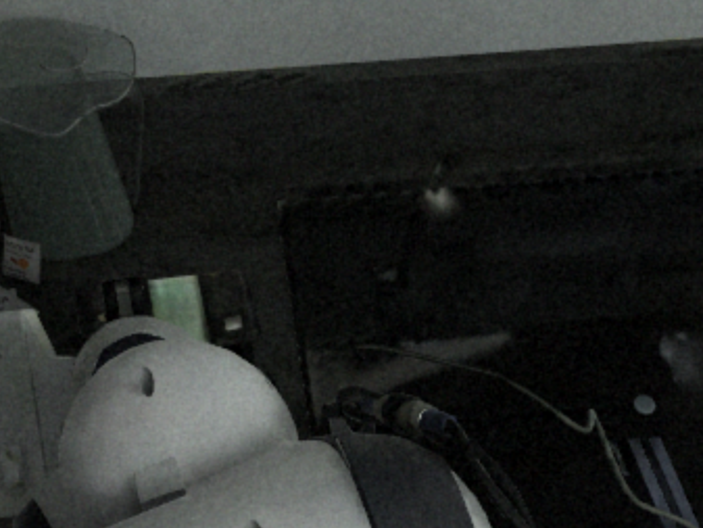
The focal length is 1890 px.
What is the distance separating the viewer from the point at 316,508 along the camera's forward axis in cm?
70.4

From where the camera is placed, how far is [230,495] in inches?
28.25

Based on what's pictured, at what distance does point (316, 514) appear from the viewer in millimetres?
702

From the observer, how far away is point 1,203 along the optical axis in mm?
1638

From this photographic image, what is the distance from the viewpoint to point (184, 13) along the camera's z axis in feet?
5.10

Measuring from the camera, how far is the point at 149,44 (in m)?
1.58

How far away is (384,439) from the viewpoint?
0.74 m

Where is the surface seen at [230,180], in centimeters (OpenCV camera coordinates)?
(-10.6, -7.3, 166.6)

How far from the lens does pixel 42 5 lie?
5.010 feet

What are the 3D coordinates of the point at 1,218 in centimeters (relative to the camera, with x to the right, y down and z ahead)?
(-30.1, -3.9, 162.8)
